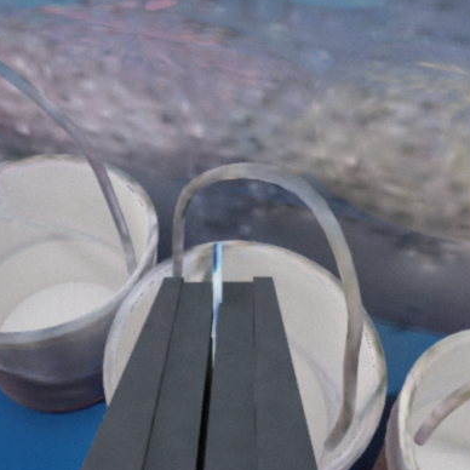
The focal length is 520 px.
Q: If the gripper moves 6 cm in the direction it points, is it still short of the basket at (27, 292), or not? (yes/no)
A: yes
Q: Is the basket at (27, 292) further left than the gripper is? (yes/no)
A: yes
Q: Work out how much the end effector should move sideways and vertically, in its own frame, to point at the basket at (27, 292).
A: left: 8.4 cm, then down: 4.4 cm
